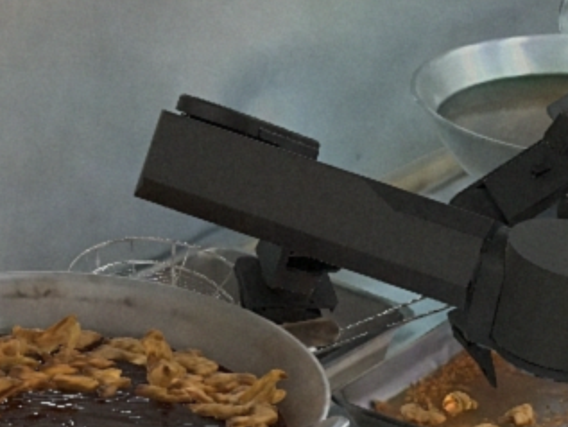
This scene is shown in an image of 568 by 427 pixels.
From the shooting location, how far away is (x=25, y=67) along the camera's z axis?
3.03 metres

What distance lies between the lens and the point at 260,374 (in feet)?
8.47

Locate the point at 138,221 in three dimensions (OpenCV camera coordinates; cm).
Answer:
(-18.3, 1.0, 329.2)

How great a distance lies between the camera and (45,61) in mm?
3056

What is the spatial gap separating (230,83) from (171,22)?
6.84 inches

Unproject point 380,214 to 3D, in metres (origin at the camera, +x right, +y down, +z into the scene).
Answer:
(0.086, 0.001, 2.326)

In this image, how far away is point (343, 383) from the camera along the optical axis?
3.15 meters

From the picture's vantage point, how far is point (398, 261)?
2.32 meters

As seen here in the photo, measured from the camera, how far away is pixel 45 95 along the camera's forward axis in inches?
120.90

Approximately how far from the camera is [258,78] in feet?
11.31

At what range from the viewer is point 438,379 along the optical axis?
324.0 centimetres

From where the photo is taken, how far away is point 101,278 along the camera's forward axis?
106.41 inches

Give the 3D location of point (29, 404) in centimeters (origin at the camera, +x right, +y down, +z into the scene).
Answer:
(-24.5, 18.4, 251.3)
